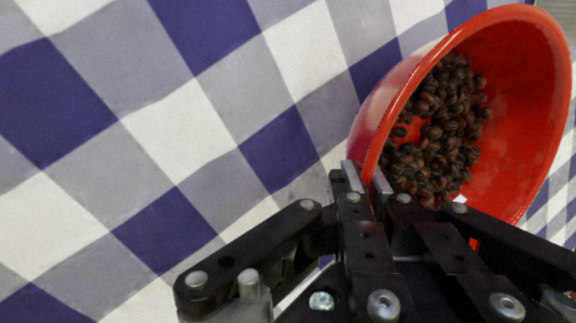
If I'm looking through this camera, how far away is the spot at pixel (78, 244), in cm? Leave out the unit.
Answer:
16.9
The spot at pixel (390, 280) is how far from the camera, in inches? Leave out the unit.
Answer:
3.0
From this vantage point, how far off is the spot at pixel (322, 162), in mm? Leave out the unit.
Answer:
220
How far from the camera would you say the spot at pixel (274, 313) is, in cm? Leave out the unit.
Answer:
25.4
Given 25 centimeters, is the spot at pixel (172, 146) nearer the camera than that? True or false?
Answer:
true
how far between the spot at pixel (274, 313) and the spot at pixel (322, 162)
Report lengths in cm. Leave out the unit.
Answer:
12.5
